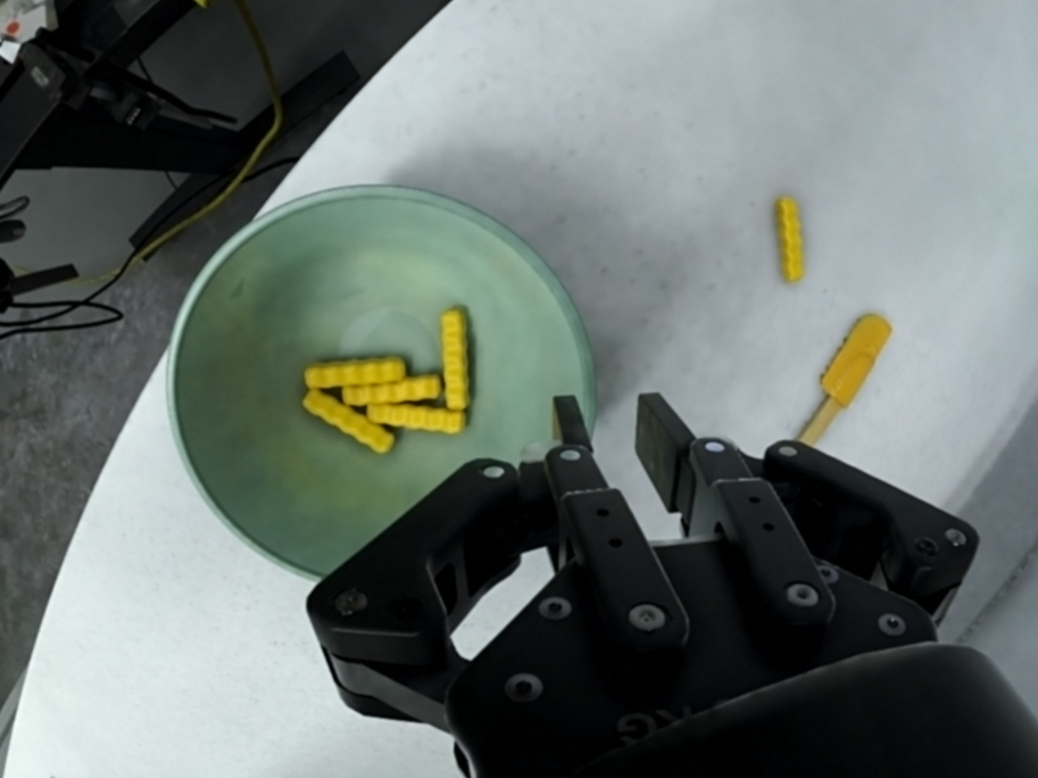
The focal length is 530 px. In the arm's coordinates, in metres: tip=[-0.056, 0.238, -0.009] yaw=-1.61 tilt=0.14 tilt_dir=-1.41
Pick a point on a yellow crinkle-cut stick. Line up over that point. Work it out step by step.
Yellow crinkle-cut stick: at (375, 433)
Going straight down, the gripper lands at: (573, 381)
Offset right in the picture ≈ -0.087 m
Offset up in the picture ≈ -0.039 m
Picture right, in the arm's axes = (cos(yaw), sin(yaw)) = (cos(-1.61), sin(-1.61)) = (-0.039, -0.999)
Picture up, in the arm's axes = (-sin(yaw), cos(yaw)) = (0.999, -0.039)
Move = offset right * picture right + offset up * picture up = -0.087 * (-0.039, -0.999) + (-0.039) * (0.999, -0.039) = (-0.036, 0.088) m
New position = tip + move = (-0.056, 0.238) + (-0.036, 0.088) = (-0.092, 0.326) m
Distance to move = sqrt((-0.036)^2 + 0.088^2) = 0.095 m
Lined up before moving (within 0.02 m)? 0.095 >= 0.02, so no
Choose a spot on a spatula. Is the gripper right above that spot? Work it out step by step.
Spatula: at (873, 337)
Going straight down, the gripper lands at: (573, 381)
Offset right in the picture ≈ 0.241 m
Offset up in the picture ≈ -0.012 m (as if seen from straight overhead; perspective puts the point's pixel above the landing spot)
Picture right, in the arm's axes = (cos(yaw), sin(yaw)) = (cos(-1.61), sin(-1.61)) = (-0.039, -0.999)
Picture up, in the arm's axes = (-sin(yaw), cos(yaw)) = (0.999, -0.039)
Move = offset right * picture right + offset up * picture up = 0.241 * (-0.039, -0.999) + (-0.012) * (0.999, -0.039) = (-0.021, -0.240) m
New position = tip + move = (-0.056, 0.238) + (-0.021, -0.240) = (-0.077, -0.002) m
Distance to move = sqrt((-0.021)^2 + (-0.240)^2) = 0.241 m
Lined up (within 0.02 m)? 0.241 >= 0.02, so no
